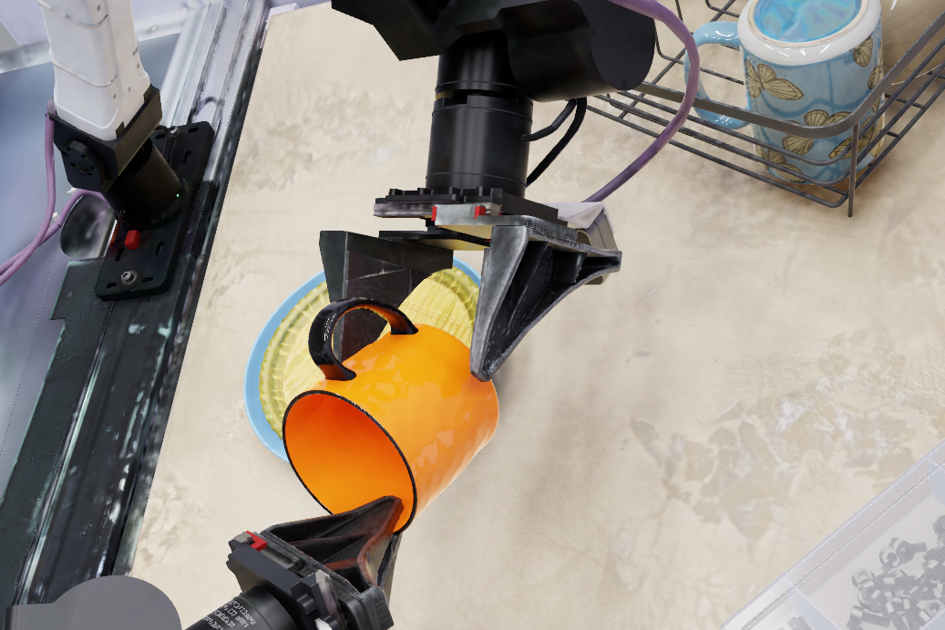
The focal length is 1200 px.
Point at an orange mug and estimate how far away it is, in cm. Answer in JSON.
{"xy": [394, 436], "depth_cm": 58.4}
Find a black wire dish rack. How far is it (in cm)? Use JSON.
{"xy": [728, 108], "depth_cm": 75.7}
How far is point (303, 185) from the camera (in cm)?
103.7
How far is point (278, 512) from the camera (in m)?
0.843
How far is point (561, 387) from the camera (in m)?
0.820
